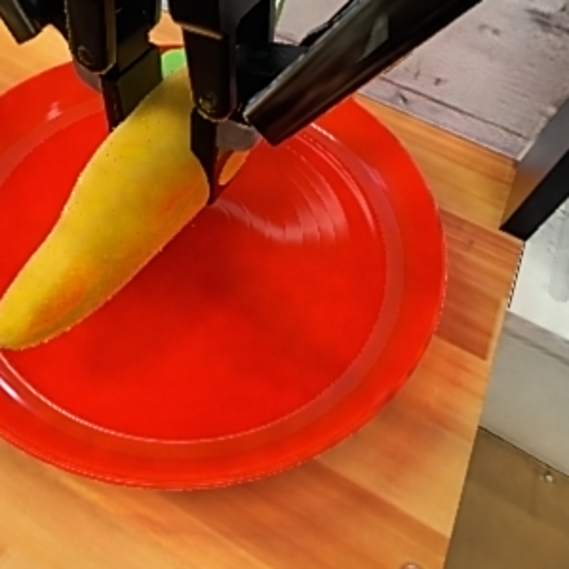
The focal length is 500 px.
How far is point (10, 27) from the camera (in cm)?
13.1
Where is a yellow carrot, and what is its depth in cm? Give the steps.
Position in the image: (103, 225)
Endpoints: (76, 186), (161, 247)
Size in pixels = √((161 - 76)² + (247 - 186)²) = 105 px
True size ≈ 2.9 cm
Distance = focal length × true size / size in pixels = 500 × 2.9 / 105 = 13.8 cm
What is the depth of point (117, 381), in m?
0.155
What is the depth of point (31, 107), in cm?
20.6
